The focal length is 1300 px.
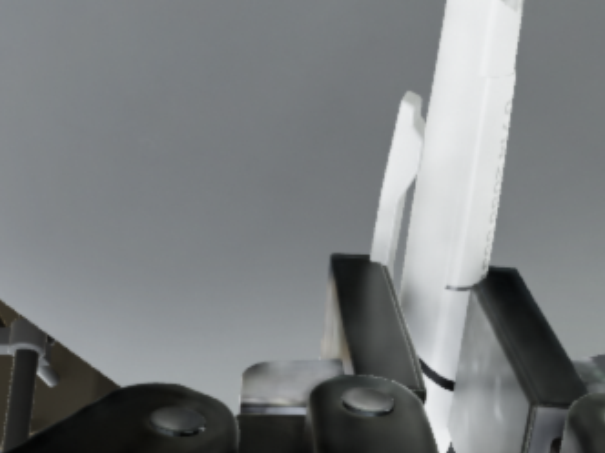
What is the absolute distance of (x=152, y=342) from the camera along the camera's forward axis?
55.2 cm

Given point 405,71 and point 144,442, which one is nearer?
point 144,442

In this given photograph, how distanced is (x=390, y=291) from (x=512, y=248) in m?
0.336

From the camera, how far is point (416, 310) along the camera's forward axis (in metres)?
0.165

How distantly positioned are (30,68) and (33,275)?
129 mm

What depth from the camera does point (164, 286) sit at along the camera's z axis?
512mm

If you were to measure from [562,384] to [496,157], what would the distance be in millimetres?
30

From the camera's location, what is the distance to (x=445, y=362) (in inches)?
6.57

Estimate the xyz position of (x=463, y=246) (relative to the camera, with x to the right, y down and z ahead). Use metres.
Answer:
(0.019, 0.002, 0.161)

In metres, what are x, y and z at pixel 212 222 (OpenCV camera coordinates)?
(-0.033, -0.001, 0.473)

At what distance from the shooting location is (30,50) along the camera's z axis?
1.285 feet

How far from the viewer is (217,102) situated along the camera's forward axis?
41.4 cm

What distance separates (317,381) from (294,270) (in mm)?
361

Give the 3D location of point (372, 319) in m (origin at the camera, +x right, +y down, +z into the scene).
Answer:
(0.008, 0.010, 0.150)

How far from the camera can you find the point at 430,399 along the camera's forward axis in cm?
16.9

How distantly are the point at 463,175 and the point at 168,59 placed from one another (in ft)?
0.820

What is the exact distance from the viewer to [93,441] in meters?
0.114

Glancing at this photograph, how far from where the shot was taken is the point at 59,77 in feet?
1.322
